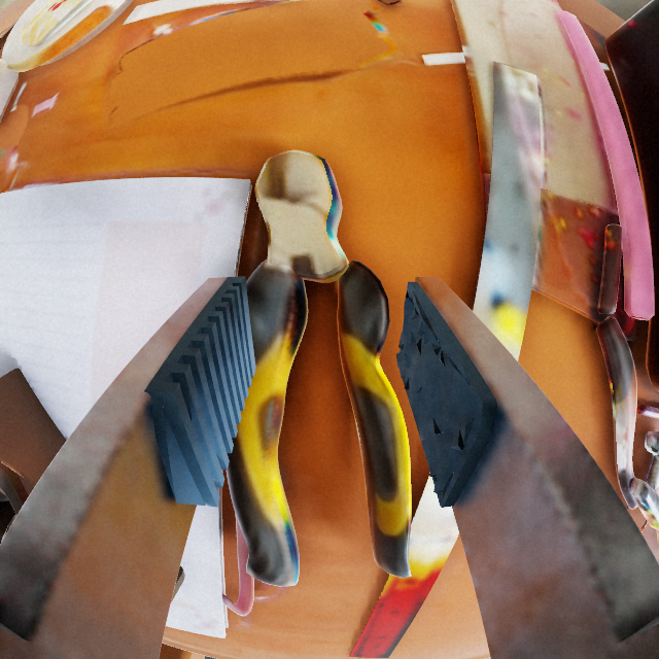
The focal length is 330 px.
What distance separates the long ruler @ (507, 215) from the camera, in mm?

111 millimetres

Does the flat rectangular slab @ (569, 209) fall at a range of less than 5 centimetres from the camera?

No

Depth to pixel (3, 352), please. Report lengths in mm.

99 millimetres

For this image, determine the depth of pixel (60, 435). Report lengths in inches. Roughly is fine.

4 inches

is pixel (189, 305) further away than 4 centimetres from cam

Yes

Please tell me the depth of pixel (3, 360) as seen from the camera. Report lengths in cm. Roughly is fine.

10 centimetres

